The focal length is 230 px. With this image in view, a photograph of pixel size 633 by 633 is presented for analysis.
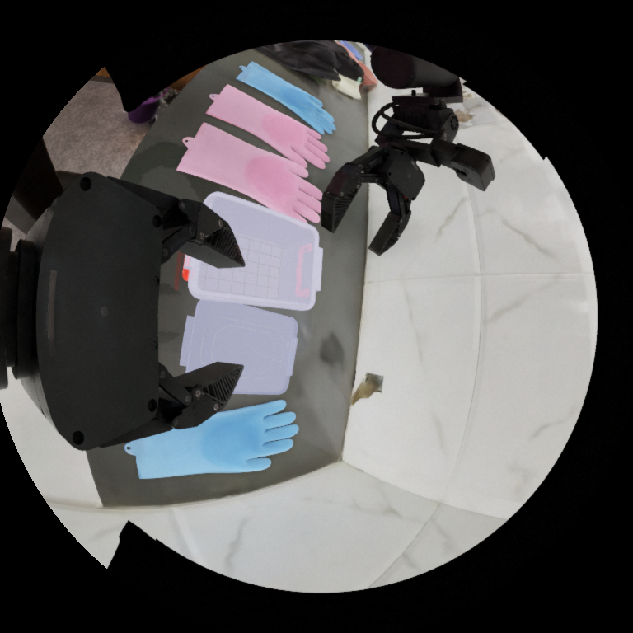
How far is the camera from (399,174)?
0.23 meters

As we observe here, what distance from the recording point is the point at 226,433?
0.33 meters

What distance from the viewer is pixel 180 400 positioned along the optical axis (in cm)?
9.8

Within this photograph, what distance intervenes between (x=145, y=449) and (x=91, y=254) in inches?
14.01

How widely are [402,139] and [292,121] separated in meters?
0.34

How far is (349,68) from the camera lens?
0.48 m

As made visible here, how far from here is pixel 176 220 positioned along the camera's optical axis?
0.10 metres

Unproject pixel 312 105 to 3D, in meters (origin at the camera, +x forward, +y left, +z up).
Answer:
(0.440, 0.010, 0.596)

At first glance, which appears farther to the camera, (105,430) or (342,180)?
(342,180)

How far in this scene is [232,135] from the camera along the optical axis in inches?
12.40

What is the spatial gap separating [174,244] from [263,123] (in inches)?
18.43

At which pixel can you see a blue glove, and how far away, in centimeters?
(288, 98), 38.6 centimeters

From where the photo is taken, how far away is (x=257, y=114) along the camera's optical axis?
0.34m

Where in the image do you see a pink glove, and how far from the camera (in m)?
[260, 121], 0.350 m

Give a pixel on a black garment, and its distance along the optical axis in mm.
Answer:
[328, 72], 438 mm

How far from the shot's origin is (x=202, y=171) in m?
0.29

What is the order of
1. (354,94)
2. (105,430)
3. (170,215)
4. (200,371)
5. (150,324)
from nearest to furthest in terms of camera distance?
(105,430) → (150,324) → (170,215) → (200,371) → (354,94)

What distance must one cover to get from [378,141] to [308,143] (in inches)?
10.51

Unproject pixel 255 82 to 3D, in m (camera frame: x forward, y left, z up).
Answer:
(0.322, 0.149, 0.568)

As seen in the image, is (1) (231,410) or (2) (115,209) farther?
(1) (231,410)
